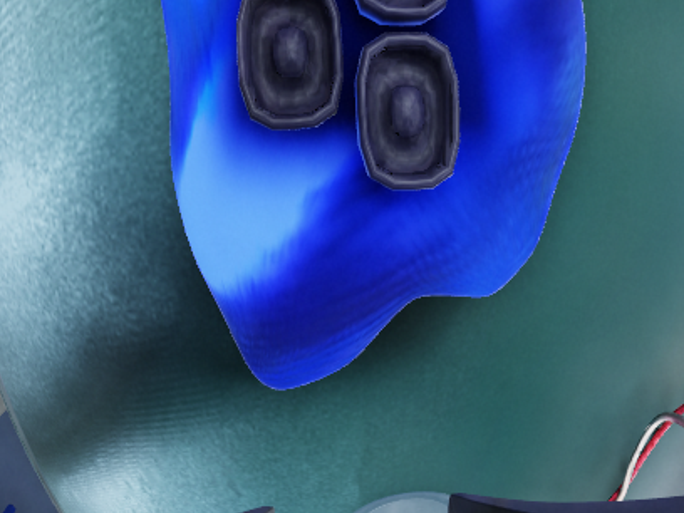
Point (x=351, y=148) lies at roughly 5.4 inches from the camera.
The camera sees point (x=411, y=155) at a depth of 5.3 inches.
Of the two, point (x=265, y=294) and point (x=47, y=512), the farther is point (x=47, y=512).
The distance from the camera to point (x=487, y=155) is 5.5 inches.
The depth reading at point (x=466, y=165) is 5.5 inches.
